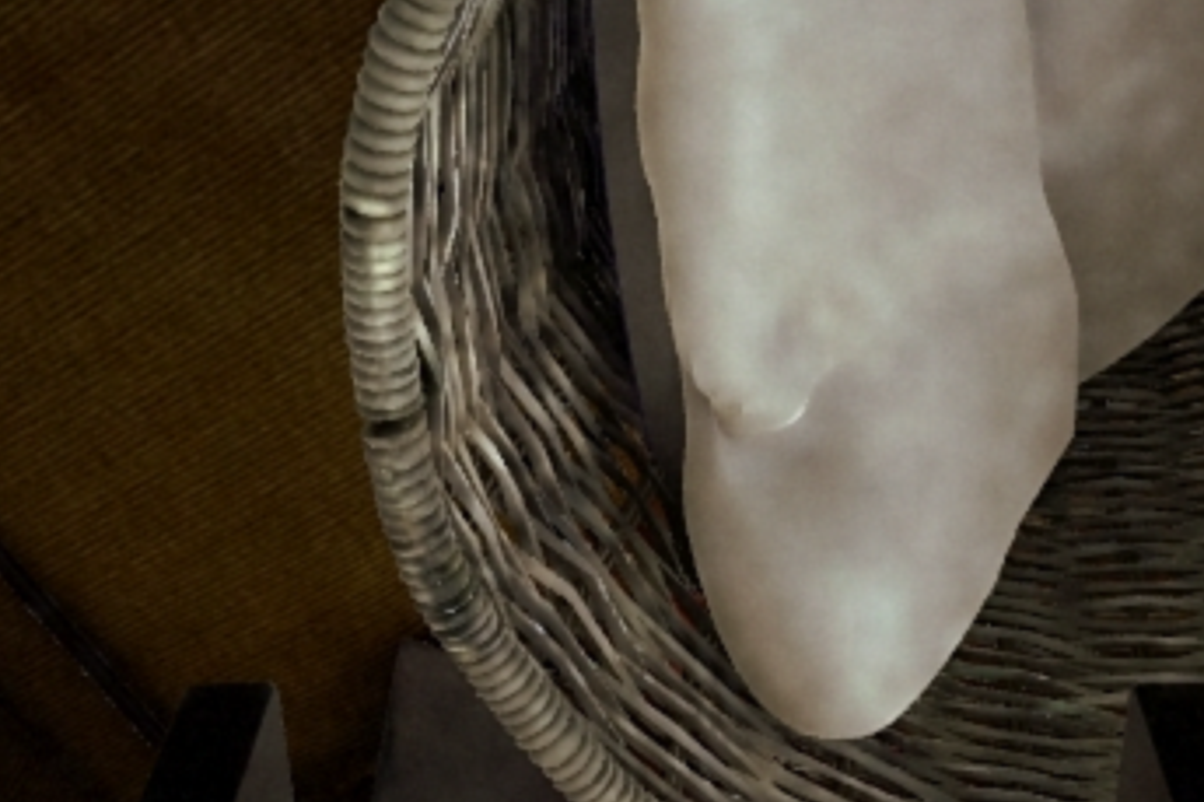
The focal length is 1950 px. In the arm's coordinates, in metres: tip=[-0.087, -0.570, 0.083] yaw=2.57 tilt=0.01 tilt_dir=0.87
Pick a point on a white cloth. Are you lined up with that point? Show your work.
White cloth: at (925, 68)
Going straight down, the gripper lands at: (704, 165)
Gap right in the picture ≈ 0.036 m
Gap up in the picture ≈ 0.007 m
Picture right, in the arm's axes = (cos(yaw), sin(yaw)) = (cos(2.57), sin(2.57)) = (-0.841, 0.541)
Picture up, in the arm's axes = (-sin(yaw), cos(yaw)) = (-0.541, -0.841)
Move = gap right * picture right + gap up * picture up = 0.036 * (-0.841, 0.541) + 0.007 * (-0.541, -0.841) = (-0.034, 0.014) m
Goal = tip + move = (-0.087, -0.570) + (-0.034, 0.014) = (-0.121, -0.556) m
Length of the move = sqrt((-0.034)^2 + 0.014^2) = 0.037 m
Lined up (within 0.02 m)? 0.037 >= 0.02, so no
